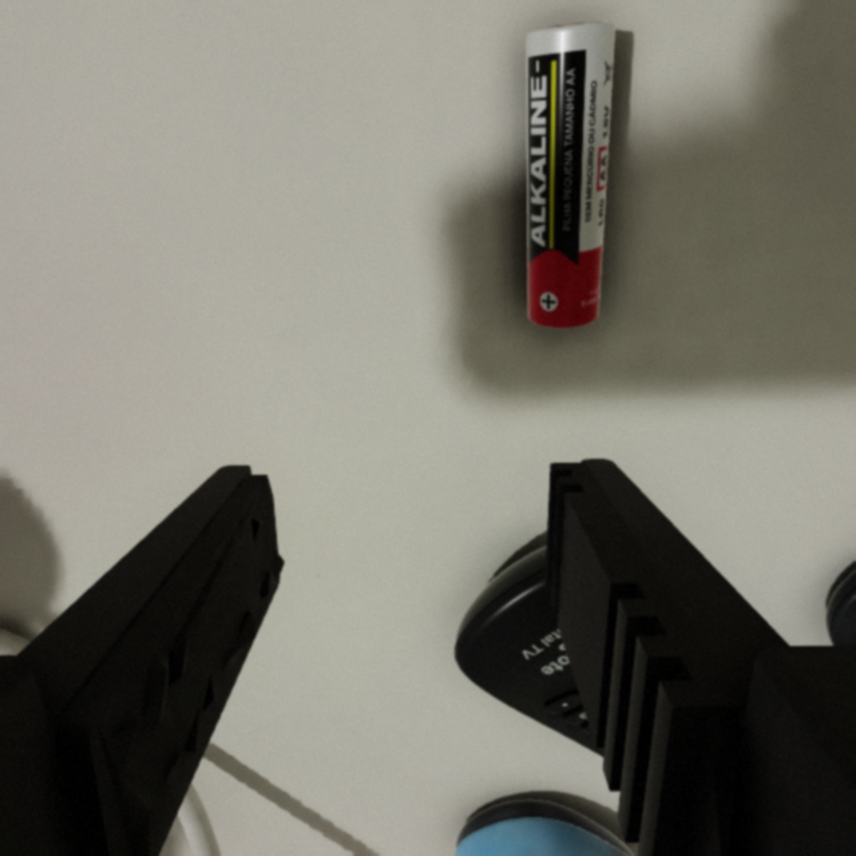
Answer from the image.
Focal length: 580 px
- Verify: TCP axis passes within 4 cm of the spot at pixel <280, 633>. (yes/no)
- No
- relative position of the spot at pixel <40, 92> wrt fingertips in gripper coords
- Left by 6.7 cm, up by 5.7 cm, forward by 5.2 cm
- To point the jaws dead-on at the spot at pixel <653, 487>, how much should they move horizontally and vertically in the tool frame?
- Right by 5.9 cm, down by 2.9 cm
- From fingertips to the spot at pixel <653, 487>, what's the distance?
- 10.0 cm
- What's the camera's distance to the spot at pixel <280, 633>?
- 17.1 cm
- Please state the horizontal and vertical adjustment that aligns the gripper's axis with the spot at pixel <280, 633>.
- Left by 4.3 cm, down by 7.9 cm
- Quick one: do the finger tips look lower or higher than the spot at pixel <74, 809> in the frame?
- Higher
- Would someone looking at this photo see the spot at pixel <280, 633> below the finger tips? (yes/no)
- Yes
